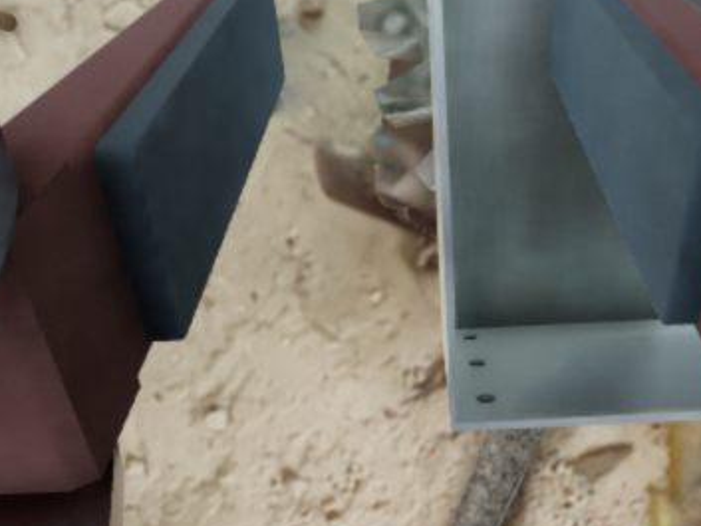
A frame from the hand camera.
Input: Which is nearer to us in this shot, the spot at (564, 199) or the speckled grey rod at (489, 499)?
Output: the spot at (564, 199)
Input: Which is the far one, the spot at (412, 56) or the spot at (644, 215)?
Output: the spot at (412, 56)
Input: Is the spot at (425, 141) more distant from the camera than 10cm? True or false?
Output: true
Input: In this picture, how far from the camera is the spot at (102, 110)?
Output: 5.8cm
